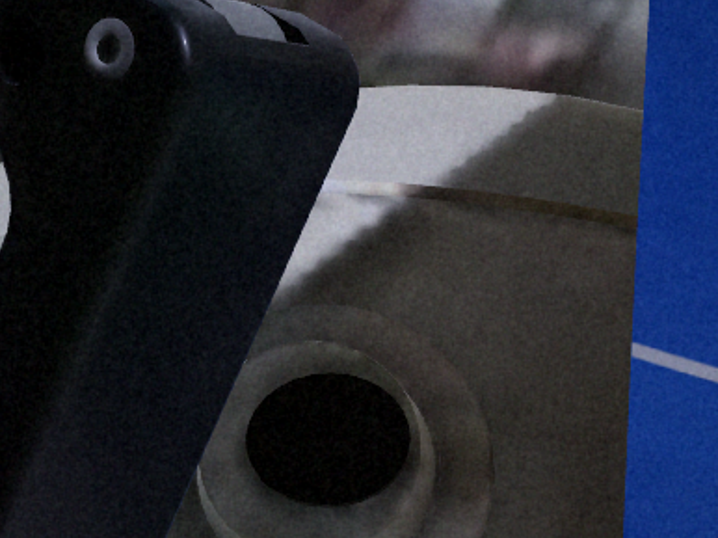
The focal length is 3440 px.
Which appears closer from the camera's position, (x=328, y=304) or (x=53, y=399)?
(x=53, y=399)

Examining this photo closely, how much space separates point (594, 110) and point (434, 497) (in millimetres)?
87

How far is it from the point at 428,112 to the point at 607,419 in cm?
7.4

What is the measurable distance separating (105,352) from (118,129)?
2.0 cm

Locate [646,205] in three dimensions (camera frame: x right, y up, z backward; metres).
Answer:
(0.038, 0.008, -0.449)

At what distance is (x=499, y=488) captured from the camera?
659 millimetres

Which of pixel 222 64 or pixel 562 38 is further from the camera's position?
pixel 562 38

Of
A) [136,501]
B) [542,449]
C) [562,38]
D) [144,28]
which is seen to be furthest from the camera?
[562,38]

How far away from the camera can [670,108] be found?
0.446 meters

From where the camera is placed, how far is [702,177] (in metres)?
0.445

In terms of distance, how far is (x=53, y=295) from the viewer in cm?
29.1

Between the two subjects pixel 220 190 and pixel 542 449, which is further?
pixel 542 449

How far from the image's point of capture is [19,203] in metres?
0.294

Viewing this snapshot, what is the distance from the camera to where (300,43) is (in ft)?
0.988

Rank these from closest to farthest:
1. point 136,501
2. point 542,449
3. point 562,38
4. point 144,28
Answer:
1. point 144,28
2. point 136,501
3. point 542,449
4. point 562,38

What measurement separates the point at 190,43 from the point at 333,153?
25 mm

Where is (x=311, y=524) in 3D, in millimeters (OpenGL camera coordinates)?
(-9, -48, -641)

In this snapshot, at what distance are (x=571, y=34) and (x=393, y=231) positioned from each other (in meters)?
0.296

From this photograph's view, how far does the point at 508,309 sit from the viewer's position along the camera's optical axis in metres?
0.671

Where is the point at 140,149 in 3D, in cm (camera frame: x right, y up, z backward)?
(-1.8, 1.0, -28.7)

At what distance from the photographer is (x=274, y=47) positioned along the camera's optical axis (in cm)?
29.6

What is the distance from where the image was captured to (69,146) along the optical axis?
0.955 feet
